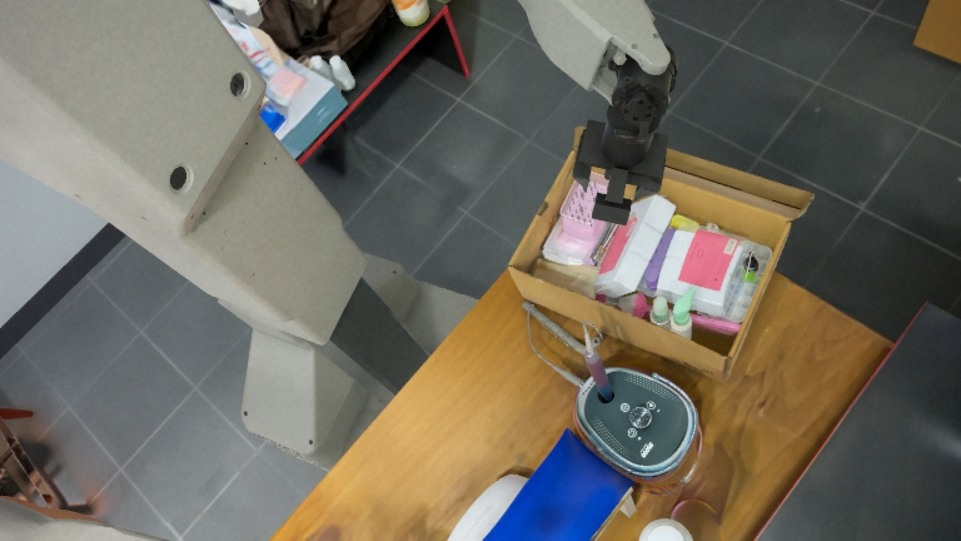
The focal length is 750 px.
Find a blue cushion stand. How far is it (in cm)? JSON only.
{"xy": [563, 482], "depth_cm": 88.5}
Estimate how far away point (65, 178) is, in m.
0.810
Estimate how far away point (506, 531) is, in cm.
87.7
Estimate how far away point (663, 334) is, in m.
0.998
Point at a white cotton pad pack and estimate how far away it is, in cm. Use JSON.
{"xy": [716, 266], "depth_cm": 104.3}
